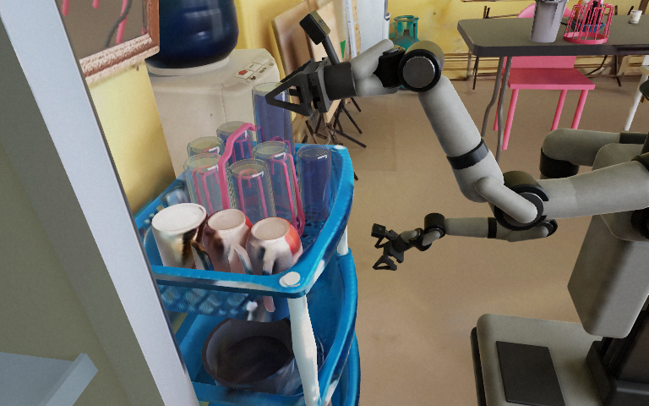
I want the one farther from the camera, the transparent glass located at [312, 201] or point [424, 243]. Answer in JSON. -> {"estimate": "point [424, 243]"}
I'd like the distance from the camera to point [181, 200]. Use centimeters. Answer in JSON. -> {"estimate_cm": 72.3}
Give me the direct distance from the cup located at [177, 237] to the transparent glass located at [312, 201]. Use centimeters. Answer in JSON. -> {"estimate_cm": 27.2}
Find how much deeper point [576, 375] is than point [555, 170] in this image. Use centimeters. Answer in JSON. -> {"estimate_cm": 15.9}
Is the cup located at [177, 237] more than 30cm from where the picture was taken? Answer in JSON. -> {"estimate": true}
